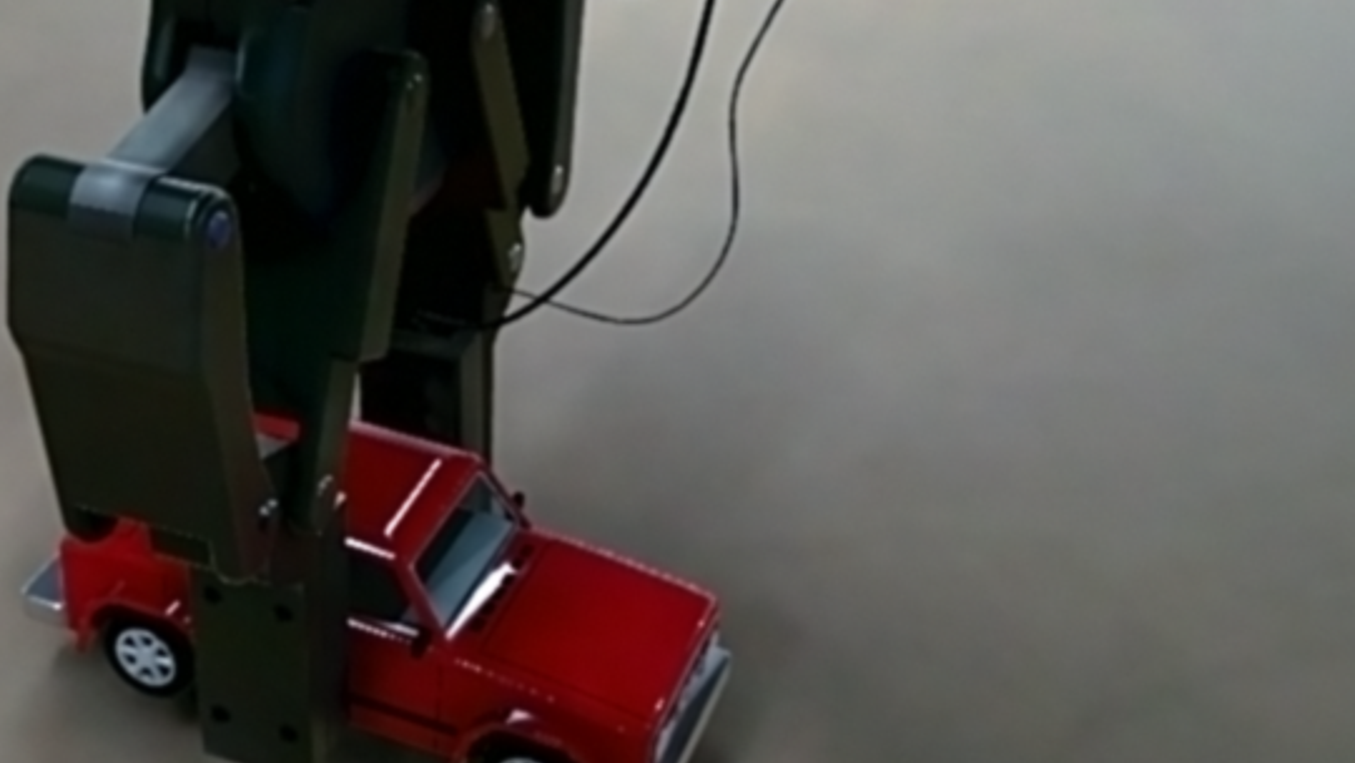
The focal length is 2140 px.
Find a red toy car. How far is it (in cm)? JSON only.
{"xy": [533, 698], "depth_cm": 33.4}
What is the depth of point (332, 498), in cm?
30.6
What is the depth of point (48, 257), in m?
0.260
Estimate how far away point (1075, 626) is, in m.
0.393
